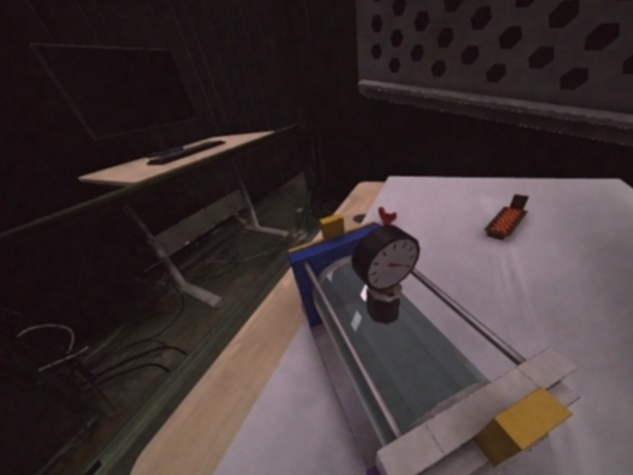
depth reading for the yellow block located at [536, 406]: 8.1 cm
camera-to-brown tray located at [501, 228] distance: 39.3 cm
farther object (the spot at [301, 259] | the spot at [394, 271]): the spot at [301, 259]
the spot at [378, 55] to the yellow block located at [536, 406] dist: 18.5 cm
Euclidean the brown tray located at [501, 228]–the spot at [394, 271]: 38.4 cm
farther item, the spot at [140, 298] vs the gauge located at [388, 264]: the spot at [140, 298]
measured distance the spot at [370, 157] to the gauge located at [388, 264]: 167.2 cm
